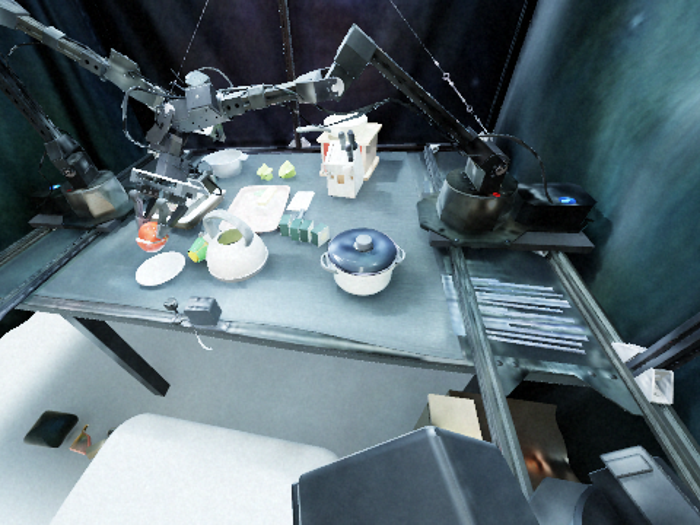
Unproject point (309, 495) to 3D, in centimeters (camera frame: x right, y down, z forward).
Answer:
(-1.2, 6.4, 7.5)

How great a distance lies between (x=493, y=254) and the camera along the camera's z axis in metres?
0.588

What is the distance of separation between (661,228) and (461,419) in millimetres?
431

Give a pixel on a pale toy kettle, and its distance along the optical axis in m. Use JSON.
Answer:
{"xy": [235, 258], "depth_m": 0.484}

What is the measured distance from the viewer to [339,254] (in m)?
0.468

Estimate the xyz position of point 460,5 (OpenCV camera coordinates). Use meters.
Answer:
(0.256, -0.638, 0.733)

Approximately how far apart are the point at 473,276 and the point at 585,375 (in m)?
0.198

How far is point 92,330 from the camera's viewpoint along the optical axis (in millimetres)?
707

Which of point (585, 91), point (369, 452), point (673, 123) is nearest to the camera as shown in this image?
point (369, 452)

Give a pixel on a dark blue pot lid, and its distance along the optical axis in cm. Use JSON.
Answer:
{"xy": [344, 254], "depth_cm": 46.6}

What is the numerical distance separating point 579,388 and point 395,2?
3.133ft

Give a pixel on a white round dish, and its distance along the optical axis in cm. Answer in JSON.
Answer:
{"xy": [171, 263], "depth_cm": 54.0}

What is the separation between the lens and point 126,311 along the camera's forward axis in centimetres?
45.1

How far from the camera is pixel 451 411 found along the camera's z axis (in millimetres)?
593

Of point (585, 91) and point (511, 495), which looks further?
point (585, 91)

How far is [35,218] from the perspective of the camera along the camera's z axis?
0.623 m

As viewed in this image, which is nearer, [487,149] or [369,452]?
[369,452]

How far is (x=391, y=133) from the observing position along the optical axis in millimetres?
944

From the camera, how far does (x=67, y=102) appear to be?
2.185ft

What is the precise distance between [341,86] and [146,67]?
869 millimetres
